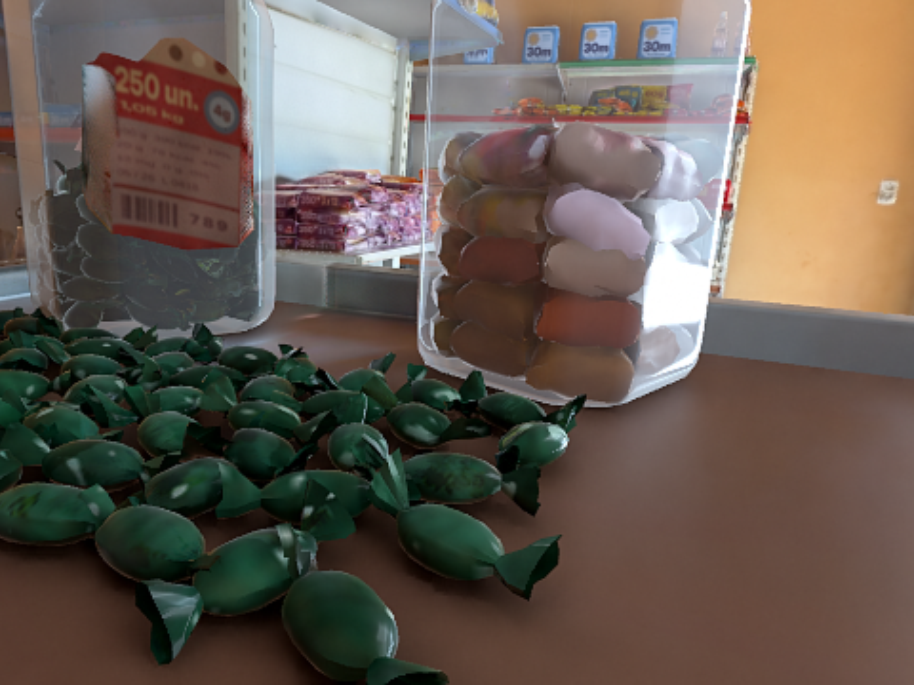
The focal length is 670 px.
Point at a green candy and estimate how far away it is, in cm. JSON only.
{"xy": [347, 625], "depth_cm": 11.0}
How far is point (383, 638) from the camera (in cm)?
11.1
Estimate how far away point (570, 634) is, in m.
0.127
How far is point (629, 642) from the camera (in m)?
0.126
